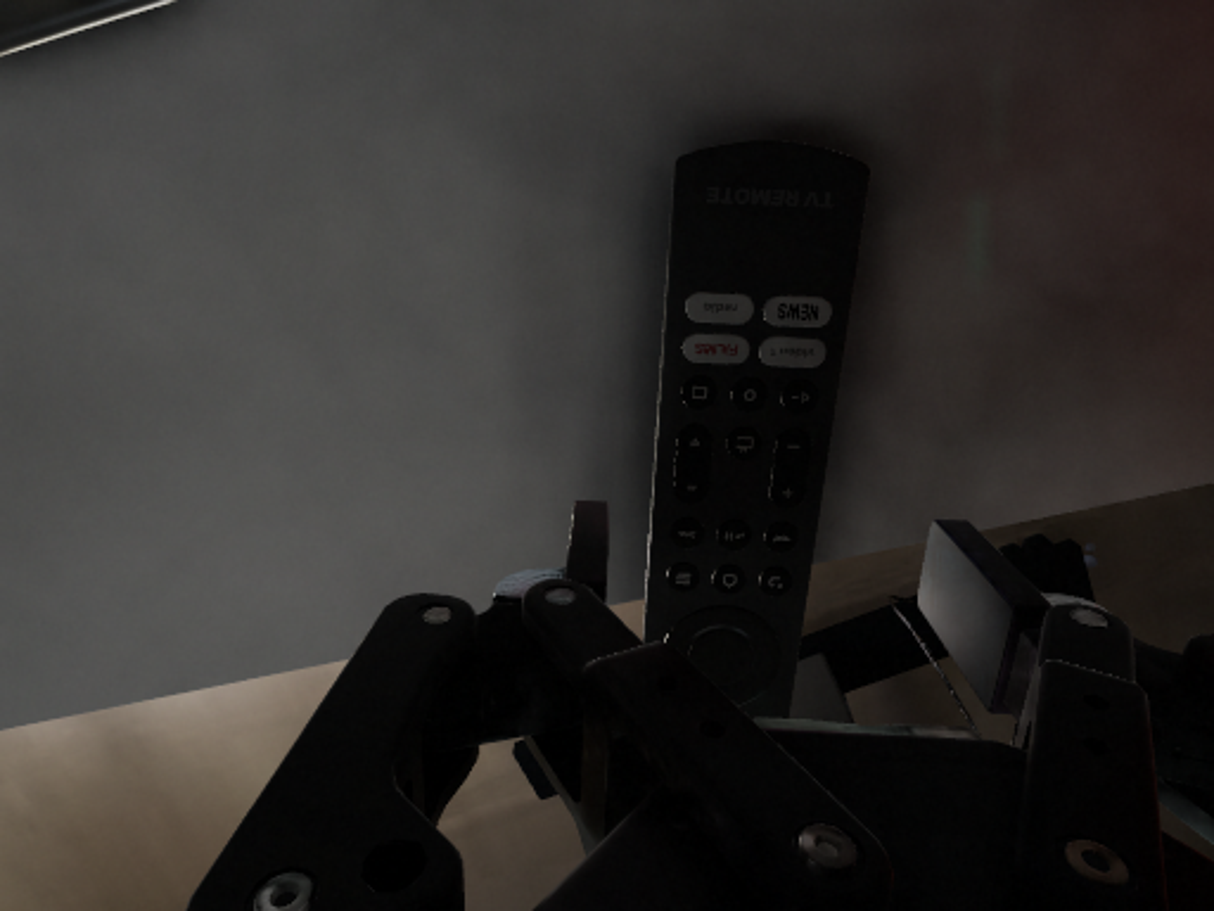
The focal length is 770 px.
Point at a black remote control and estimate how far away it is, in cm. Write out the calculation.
Location: (752, 461)
Edges: (657, 412), (831, 438)
Size in the image = √((831 - 657)² + (438 - 412)²) = 176 px
Real size ≈ 3.9 cm
Distance = focal length · real size / size in the image = 770 · 3.9 / 176 = 17.1 cm
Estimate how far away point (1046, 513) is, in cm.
19.2
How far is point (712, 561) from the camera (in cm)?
17.9
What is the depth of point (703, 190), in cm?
15.1
